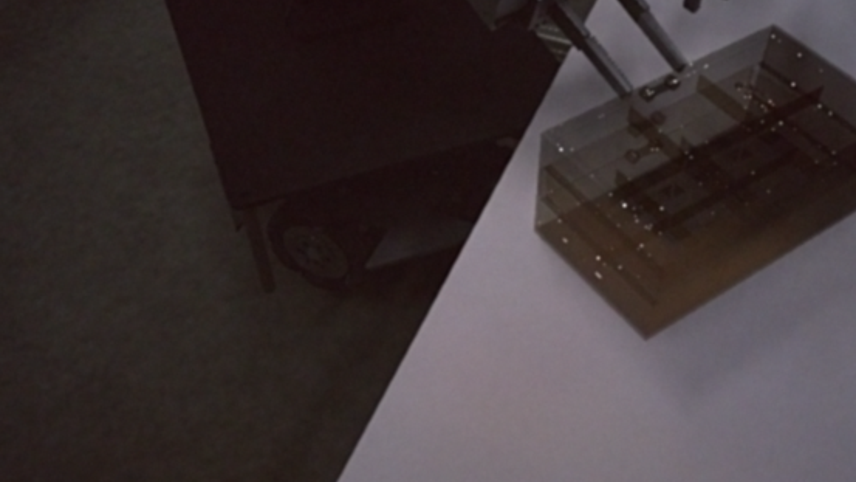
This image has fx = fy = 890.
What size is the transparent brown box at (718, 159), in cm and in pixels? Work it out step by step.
Actual size ≈ 25.9 cm
Opposite edges: (560, 257), (853, 77)
Size in the image = sqrt((853 - 560)^2 + (257 - 77)^2) = 344 px
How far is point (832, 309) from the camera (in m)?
0.657
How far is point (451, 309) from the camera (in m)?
0.655
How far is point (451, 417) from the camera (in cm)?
59.4
